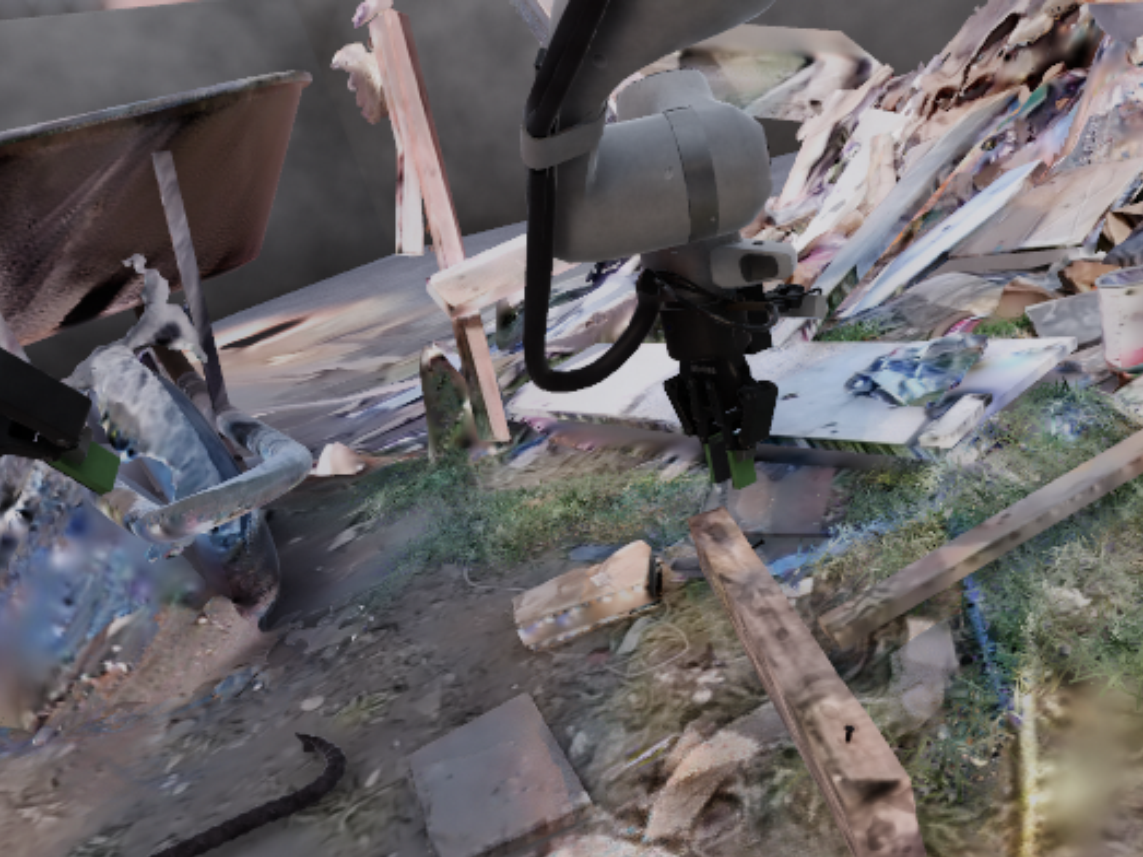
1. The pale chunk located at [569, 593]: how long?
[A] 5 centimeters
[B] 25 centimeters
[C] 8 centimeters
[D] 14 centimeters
[D] 14 centimeters
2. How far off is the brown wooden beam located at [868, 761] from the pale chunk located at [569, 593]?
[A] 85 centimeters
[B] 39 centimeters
[B] 39 centimeters
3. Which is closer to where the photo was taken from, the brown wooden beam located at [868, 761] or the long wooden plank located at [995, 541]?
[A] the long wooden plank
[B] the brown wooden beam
[B] the brown wooden beam
